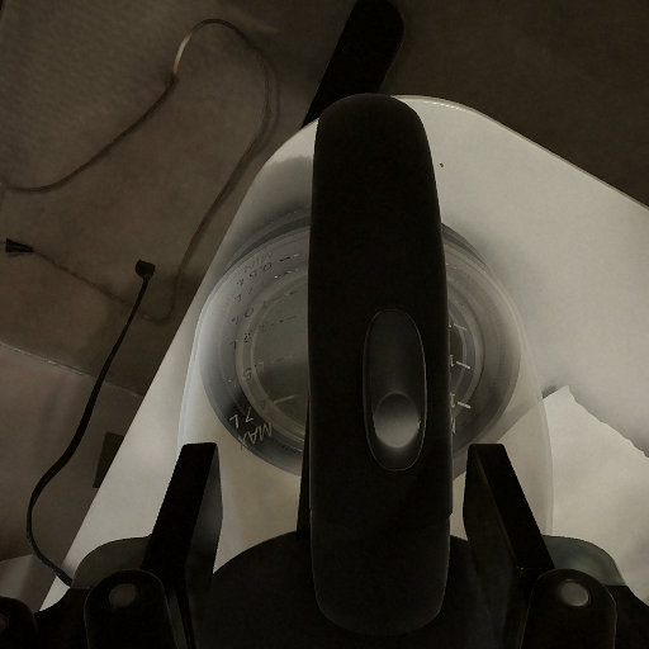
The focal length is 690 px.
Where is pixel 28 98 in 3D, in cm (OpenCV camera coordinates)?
(-44.6, -34.1, 103.9)

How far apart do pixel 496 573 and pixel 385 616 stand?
5.7 centimetres

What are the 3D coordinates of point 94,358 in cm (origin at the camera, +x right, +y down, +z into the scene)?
(-44.0, 6.4, 131.7)

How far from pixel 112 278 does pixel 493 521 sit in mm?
1168

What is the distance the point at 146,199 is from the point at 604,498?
0.913 meters

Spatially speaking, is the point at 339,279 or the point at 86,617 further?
the point at 339,279

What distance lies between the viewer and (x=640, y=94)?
3.333ft

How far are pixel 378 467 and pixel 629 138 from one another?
3.462ft

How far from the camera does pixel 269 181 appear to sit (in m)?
0.313

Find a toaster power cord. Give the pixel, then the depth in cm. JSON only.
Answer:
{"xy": [143, 266], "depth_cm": 74.9}

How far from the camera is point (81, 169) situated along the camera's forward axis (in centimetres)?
109.4

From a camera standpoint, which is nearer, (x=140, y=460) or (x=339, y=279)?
(x=339, y=279)

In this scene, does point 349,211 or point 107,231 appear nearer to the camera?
point 349,211

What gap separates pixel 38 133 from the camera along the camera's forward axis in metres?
1.070

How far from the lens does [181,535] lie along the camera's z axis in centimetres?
12.0

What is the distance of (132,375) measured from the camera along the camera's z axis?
4.396ft

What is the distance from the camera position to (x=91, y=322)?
127.0cm

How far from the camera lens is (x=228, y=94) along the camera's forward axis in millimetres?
1029
